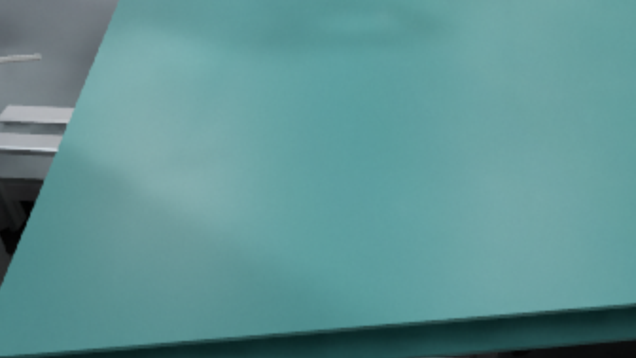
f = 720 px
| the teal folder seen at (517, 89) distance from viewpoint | 11.0 in |
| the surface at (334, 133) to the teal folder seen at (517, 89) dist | 3.1 in |
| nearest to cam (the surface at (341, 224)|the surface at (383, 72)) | The surface at (341, 224) |
